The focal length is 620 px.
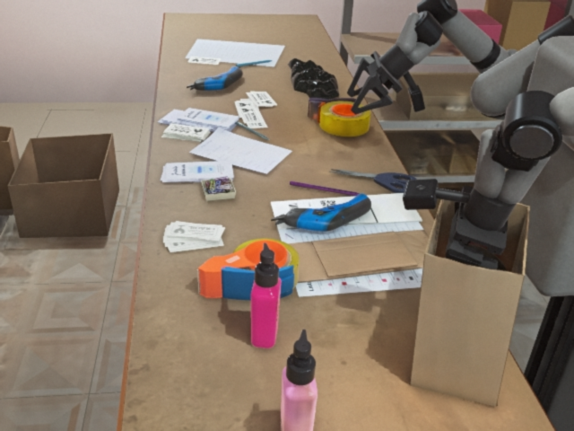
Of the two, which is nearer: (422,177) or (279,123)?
(279,123)

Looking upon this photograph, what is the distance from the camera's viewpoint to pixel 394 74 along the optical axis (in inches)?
48.09

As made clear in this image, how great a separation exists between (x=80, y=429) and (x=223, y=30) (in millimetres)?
1472

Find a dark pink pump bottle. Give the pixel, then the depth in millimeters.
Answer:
(265, 338), 939 millimeters

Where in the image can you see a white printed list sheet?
(383, 281)

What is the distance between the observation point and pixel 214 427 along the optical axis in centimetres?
82.7

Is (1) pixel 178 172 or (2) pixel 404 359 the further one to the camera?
(1) pixel 178 172

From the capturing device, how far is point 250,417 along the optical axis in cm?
84.3

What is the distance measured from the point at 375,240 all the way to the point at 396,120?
1.342m

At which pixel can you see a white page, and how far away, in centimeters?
[266, 51], 214.2 centimeters

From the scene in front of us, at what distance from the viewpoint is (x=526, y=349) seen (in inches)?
89.99

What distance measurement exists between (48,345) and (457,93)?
1.790m

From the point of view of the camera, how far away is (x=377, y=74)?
119.3cm

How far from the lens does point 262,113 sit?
170.4 centimetres

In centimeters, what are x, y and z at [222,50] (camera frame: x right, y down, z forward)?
(-21.9, -56.2, 213.1)

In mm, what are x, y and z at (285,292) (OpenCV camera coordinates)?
(-2, 129, 1048)

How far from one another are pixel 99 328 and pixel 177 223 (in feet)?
4.046

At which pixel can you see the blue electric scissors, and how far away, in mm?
(221, 83), 1811 mm

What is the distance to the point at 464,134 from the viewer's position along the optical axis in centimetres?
276.8

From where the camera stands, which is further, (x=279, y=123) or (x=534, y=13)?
(x=534, y=13)

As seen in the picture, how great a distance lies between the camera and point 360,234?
1.223m
